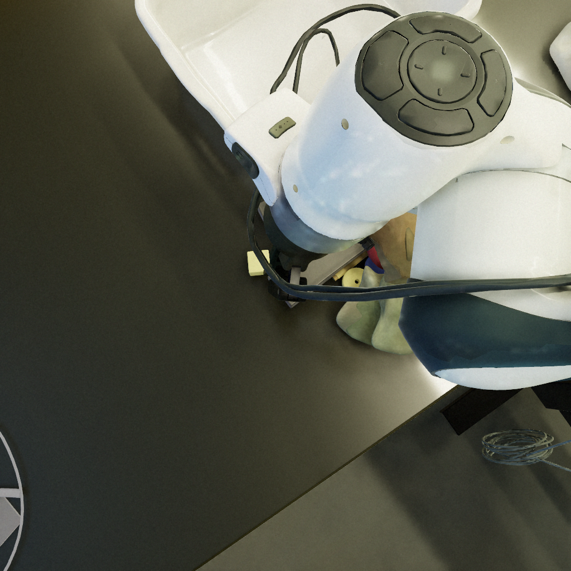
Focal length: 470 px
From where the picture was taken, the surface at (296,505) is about 125.9 centimeters away.
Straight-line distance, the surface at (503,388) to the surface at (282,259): 23.4 centimeters.
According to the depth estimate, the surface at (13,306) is 61.5 centimeters from the camera.
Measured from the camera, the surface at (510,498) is 126.3 centimeters away.
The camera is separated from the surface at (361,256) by 61.9 centimeters.
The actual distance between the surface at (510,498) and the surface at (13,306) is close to 127.0 centimeters.
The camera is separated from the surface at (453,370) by 26.3 centimeters.
